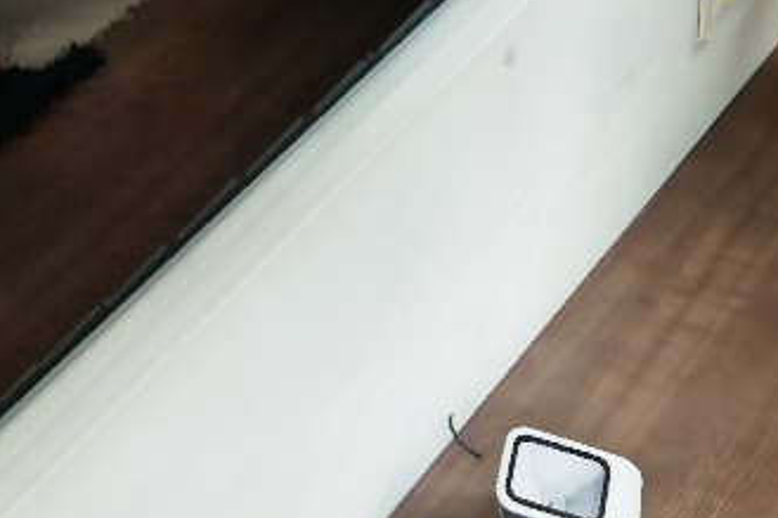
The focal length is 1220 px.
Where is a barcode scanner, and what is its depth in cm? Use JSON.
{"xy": [599, 500], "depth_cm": 98.6}
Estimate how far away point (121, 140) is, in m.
0.72
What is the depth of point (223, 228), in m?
0.81
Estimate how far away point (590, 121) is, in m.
1.12
